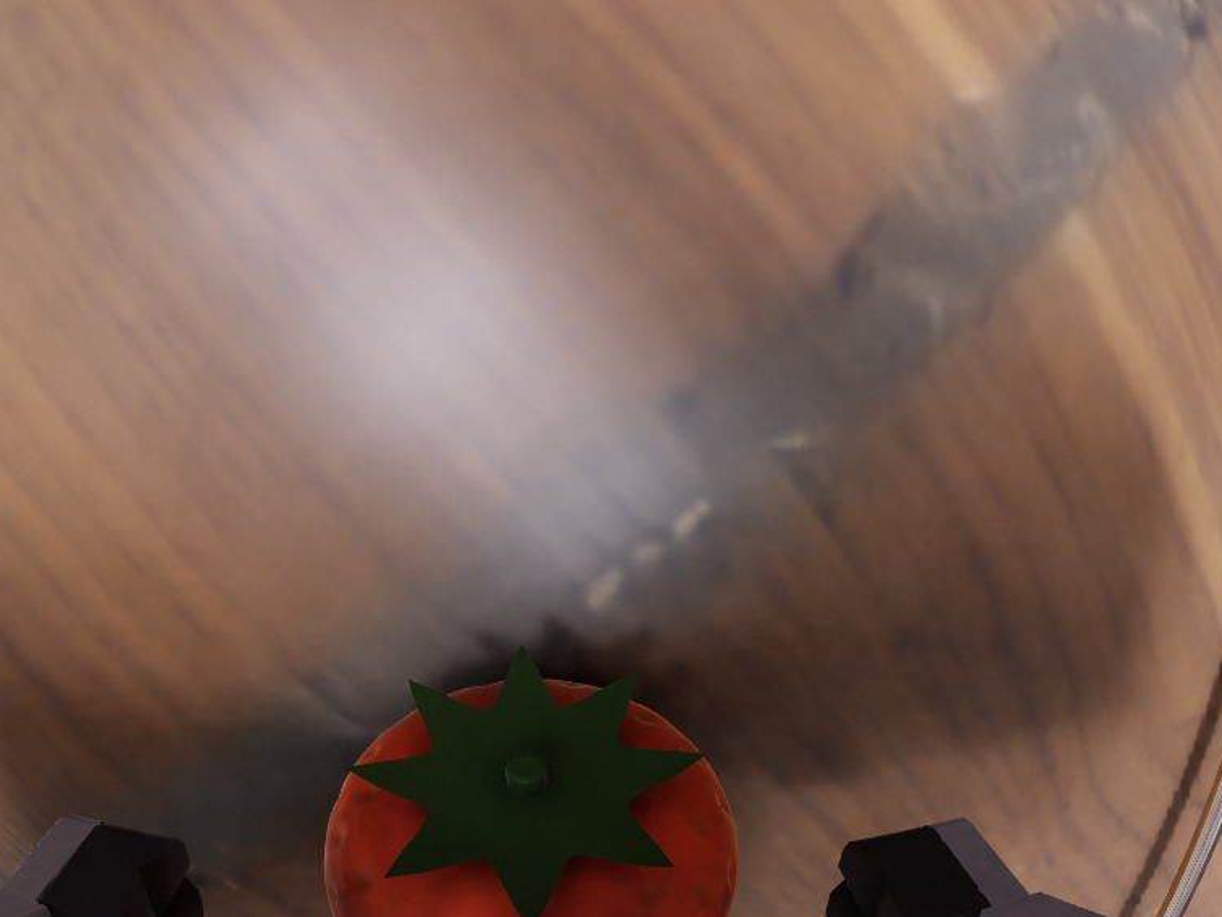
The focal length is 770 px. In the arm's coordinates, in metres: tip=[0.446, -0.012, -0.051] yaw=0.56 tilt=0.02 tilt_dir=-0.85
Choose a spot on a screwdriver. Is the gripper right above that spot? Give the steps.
Screwdriver: pixel (1180, 900)
Where the gripper would land: (514, 794)
Gap right in the image ~ 0.131 m
Gap up in the image ~ -0.047 m
Image right, in the arm's axes = (cos(yaw), sin(yaw)) = (cos(0.56), sin(0.56)) = (0.847, 0.531)
Image up, in the arm's axes = (-sin(yaw), cos(yaw)) = (-0.531, 0.847)
Move = gap right * image right + gap up * image up = 0.131 * (0.847, 0.531) + (-0.047) * (-0.531, 0.847) = (0.136, 0.030) m
New position = tip + move = (0.446, -0.012) + (0.136, 0.030) = (0.582, 0.018) m
Distance to move = sqrt(0.136**2 + 0.030**2) = 0.139 m
Lined up (within 0.02 m)? 0.139 >= 0.02, so no
